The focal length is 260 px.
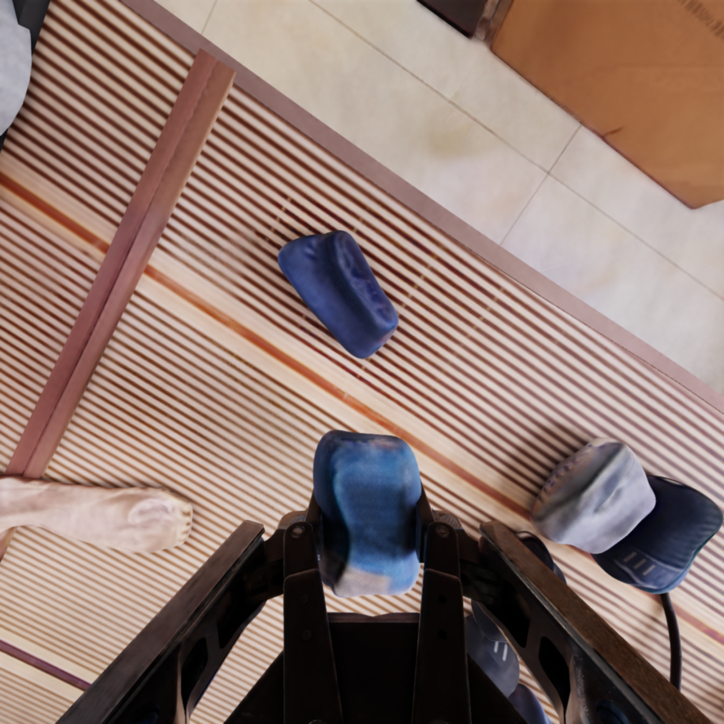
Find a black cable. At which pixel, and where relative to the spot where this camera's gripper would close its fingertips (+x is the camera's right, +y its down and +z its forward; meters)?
(666, 598), offset (0.261, 0.134, 0.075)

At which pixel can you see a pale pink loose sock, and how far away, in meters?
(163, 514), 0.219 meters

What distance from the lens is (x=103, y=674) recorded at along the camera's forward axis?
0.06 m

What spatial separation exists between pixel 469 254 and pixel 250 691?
0.23 metres

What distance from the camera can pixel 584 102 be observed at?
0.54 m

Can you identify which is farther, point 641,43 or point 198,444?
point 641,43

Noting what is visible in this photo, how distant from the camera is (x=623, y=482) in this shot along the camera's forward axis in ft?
0.59

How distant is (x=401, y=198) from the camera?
18.7 cm

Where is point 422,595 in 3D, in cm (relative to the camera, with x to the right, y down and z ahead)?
(1.8, 7.0, 7.9)

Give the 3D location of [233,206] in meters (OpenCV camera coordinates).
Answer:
(-0.093, -0.112, 0.191)

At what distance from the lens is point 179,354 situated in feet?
0.69

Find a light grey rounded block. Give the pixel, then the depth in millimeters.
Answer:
(606, 477), 184 millimeters

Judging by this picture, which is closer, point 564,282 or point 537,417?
point 537,417

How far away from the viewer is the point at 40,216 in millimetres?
194

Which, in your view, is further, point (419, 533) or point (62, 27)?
point (62, 27)

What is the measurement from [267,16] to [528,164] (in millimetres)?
644

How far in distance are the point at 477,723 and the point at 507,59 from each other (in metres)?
0.92

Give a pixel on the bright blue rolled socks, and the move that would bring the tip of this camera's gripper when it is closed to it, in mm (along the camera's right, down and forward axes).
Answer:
(349, 466), offset (-9, -25, -36)

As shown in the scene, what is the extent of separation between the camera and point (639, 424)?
21.2 cm

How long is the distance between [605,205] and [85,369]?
0.95m

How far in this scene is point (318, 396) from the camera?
0.698 feet
